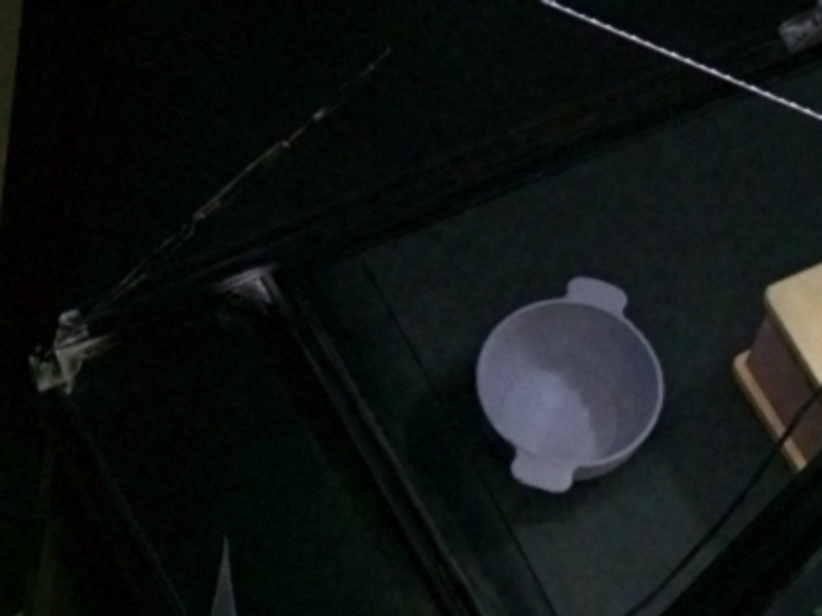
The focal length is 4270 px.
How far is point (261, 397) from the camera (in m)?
2.715
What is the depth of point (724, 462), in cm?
275.0
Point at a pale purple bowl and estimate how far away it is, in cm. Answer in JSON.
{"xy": [556, 378], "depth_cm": 275.2}
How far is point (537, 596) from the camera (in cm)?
268.9
